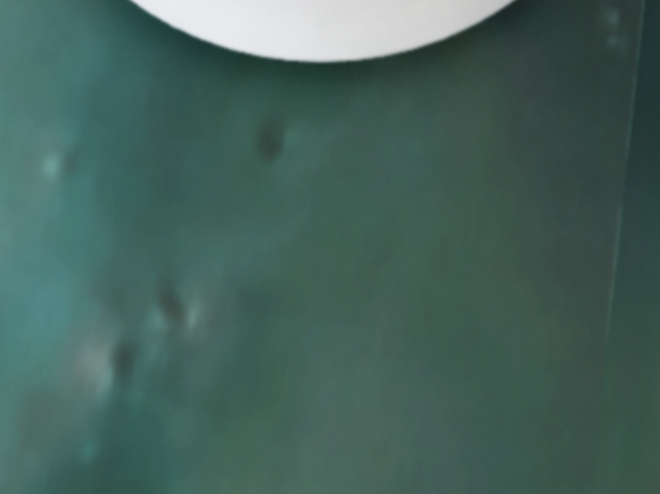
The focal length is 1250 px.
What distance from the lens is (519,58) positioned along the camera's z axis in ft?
1.119

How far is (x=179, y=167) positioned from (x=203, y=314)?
40 mm

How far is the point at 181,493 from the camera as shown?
31.8 cm

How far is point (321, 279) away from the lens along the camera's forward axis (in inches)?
12.94

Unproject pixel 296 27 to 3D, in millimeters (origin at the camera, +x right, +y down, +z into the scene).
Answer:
(-8, -53, 301)

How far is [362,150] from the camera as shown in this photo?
1.102ft

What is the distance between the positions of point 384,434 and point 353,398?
0.039ft

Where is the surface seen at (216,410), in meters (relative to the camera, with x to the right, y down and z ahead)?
(-0.029, 0.042, 0.322)

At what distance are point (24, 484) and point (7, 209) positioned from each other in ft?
0.238

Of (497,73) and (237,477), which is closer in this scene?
(237,477)

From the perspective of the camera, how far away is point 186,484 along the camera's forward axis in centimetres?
31.8

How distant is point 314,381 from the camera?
12.73 inches

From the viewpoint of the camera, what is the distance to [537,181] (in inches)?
13.15

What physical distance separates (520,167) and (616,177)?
0.026 metres

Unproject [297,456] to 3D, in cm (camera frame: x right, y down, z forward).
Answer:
(-0.8, 5.3, 31.9)

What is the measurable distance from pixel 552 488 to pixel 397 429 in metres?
0.042

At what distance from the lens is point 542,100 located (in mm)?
339

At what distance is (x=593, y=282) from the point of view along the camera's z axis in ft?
1.077

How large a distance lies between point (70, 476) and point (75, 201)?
72 millimetres
